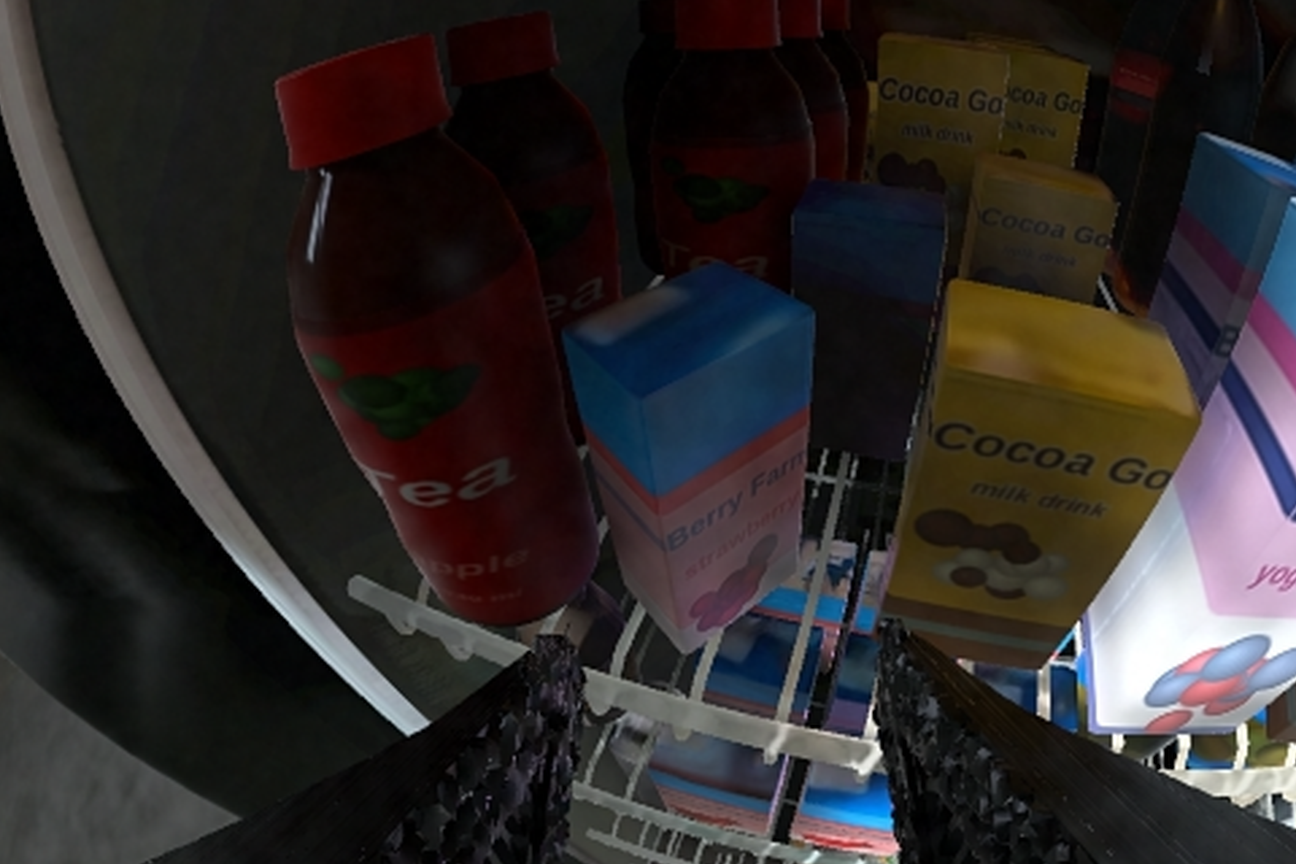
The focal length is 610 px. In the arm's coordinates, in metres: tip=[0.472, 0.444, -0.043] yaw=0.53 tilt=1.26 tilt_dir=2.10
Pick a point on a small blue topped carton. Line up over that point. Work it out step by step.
Small blue topped carton: pixel (692, 514)
Where the gripper would land: (729, 730)
Error right in the image ≈ -0.005 m
Error up in the image ≈ 0.026 m
Image right, in the arm's axes = (cos(yaw), sin(yaw)) = (cos(0.53), sin(0.53)) = (0.863, 0.506)
Image up, in the arm's axes = (-sin(yaw), cos(yaw)) = (-0.506, 0.863)
Move = error right × image right + error up × image up = -0.005 × (0.863, 0.506) + 0.026 × (-0.506, 0.863) = (-0.017, 0.020) m
New position = tip + move = (0.472, 0.444) + (-0.017, 0.020) = (0.455, 0.464) m
Length of the move = √((-0.017)² + 0.020²) = 0.026 m
Already lined up (within 0.02 m)? 0.026 ≥ 0.02, so no
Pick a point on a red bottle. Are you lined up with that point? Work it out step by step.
Red bottle: pixel (481, 514)
Where the gripper would land: (729, 730)
Error right in the image ≈ -0.049 m
Error up in the image ≈ 0.030 m
Image right, in the arm's axes = (cos(yaw), sin(yaw)) = (cos(0.53), sin(0.53)) = (0.863, 0.506)
Image up, in the arm's axes = (-sin(yaw), cos(yaw)) = (-0.506, 0.863)
Move = error right × image right + error up × image up = -0.049 × (0.863, 0.506) + 0.030 × (-0.506, 0.863) = (-0.057, 0.001) m
New position = tip + move = (0.472, 0.444) + (-0.057, 0.001) = (0.415, 0.445) m
Length of the move = √((-0.057)² + 0.001²) = 0.057 m
Lined up (within 0.02 m)? 0.057 ≥ 0.02, so no
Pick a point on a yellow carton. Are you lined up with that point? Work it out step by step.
Yellow carton: pixel (1030, 463)
Where the gripper would land: (729, 730)
Error right in the image ≈ 0.052 m
Error up in the image ≈ 0.017 m
Image right, in the arm's axes = (cos(yaw), sin(yaw)) = (cos(0.53), sin(0.53)) = (0.863, 0.506)
Image up, in the arm's axes = (-sin(yaw), cos(yaw)) = (-0.506, 0.863)
Move = error right × image right + error up × image up = 0.052 × (0.863, 0.506) + 0.017 × (-0.506, 0.863) = (0.036, 0.041) m
New position = tip + move = (0.472, 0.444) + (0.036, 0.041) = (0.508, 0.485) m
Length of the move = √(0.036² + 0.041²) = 0.055 m
Lined up (within 0.02 m)? 0.055 ≥ 0.02, so no
